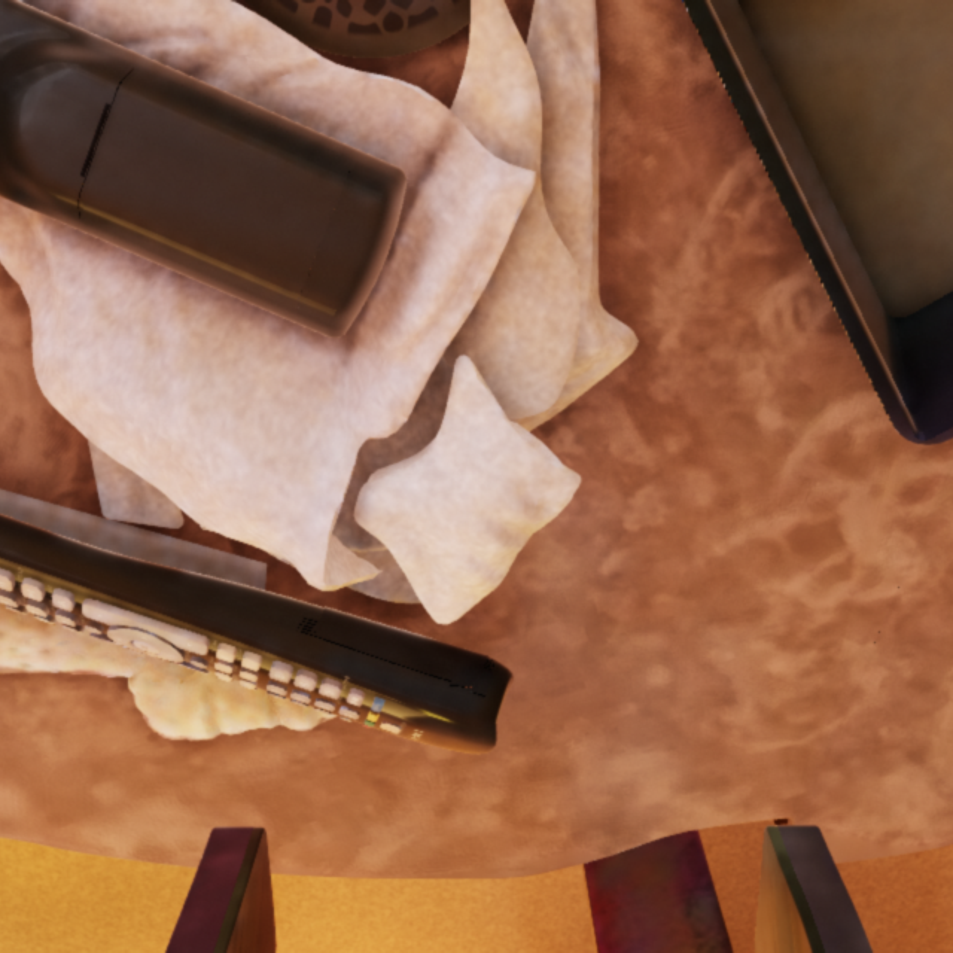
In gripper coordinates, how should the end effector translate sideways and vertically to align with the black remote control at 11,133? 0.130 m to the left, 0.082 m up.
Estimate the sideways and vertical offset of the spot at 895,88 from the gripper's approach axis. 0.117 m to the right, 0.091 m up.
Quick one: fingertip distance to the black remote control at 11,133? 0.245 m.
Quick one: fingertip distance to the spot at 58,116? 0.240 m.
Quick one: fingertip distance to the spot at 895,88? 0.283 m.
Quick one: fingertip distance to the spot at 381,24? 0.253 m.
